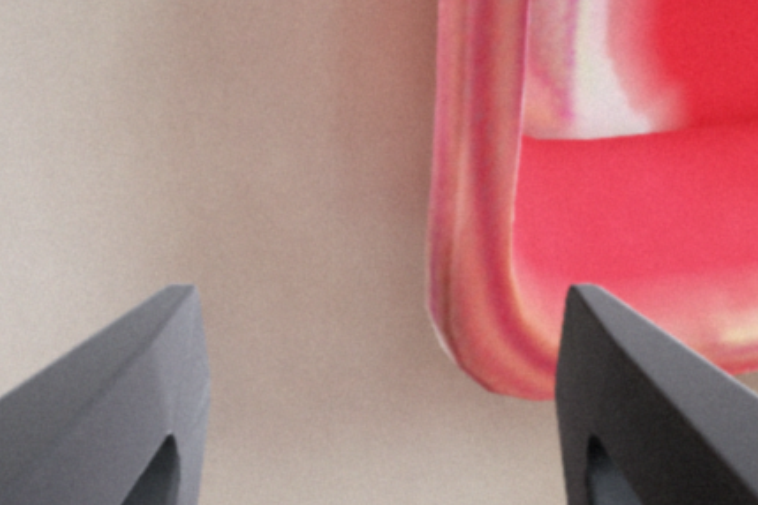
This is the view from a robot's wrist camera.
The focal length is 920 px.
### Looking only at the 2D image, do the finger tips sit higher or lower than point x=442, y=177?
The finger tips are lower in the 2D image.

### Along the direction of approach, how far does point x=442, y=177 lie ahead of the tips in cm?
Around 4.7 cm forward.

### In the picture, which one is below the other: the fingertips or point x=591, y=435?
In the picture, point x=591, y=435 is below the fingertips.

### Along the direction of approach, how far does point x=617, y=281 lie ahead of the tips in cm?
Around 6.5 cm forward.

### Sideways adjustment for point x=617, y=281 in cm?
4.3 cm right, roughly.

